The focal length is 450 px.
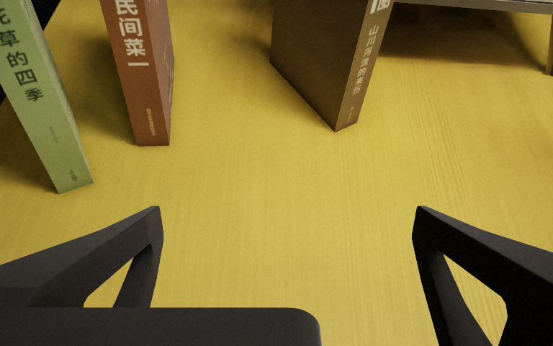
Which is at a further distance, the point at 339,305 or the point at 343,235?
the point at 343,235

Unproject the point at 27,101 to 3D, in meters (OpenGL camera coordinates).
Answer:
(-0.231, 0.066, -0.421)

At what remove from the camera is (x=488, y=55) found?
75.8cm

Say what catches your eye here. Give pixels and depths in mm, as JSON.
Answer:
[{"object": "brown book", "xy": [142, 76], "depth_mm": 495}, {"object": "green book", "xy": [65, 151], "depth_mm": 486}]

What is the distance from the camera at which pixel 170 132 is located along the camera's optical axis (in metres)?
0.602

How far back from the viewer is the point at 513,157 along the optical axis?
62.1cm

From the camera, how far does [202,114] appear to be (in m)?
0.626

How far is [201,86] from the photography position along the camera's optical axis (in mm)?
660

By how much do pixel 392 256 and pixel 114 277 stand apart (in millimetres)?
304

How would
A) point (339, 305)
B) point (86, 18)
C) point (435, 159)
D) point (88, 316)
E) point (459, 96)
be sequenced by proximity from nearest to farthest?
point (88, 316)
point (339, 305)
point (435, 159)
point (459, 96)
point (86, 18)

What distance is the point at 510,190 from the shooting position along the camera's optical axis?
585 millimetres

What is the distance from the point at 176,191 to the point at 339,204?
197 millimetres

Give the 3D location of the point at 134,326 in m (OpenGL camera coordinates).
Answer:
(-0.024, -0.026, -0.077)

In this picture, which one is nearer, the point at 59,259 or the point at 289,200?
the point at 59,259

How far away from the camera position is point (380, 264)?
1.666 ft

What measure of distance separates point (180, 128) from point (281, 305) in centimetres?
27.5

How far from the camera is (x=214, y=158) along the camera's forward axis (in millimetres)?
581

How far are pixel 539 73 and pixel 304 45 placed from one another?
41.4 centimetres
